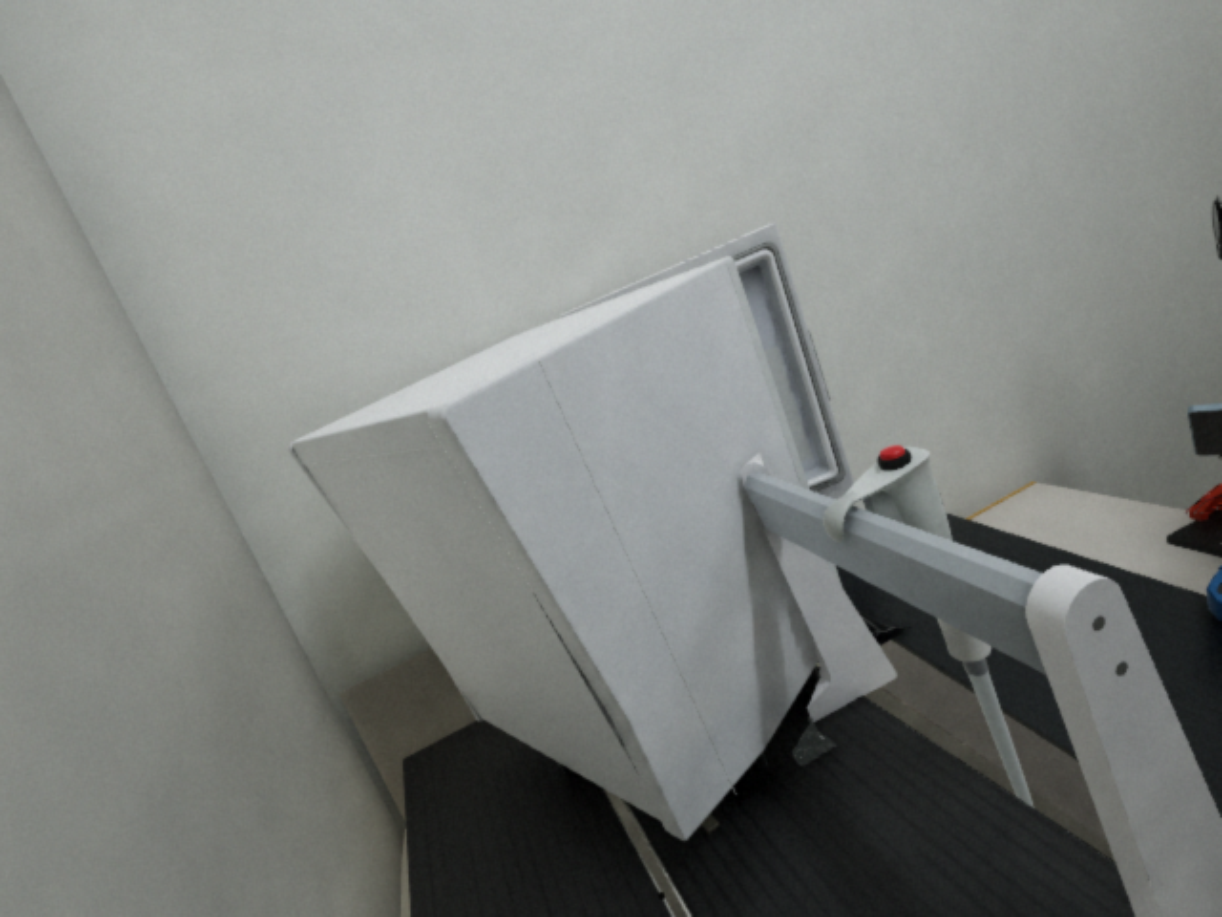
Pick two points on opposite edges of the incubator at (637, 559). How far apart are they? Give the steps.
Actual span ≈ 42.6 cm
Opposite edges: (529, 330), (750, 796)
Span in pixels = √((750 - 529)² + (796 - 330)²) = 516 px
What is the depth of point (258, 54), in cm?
62.2
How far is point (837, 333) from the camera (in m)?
0.926
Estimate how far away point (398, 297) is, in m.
0.701
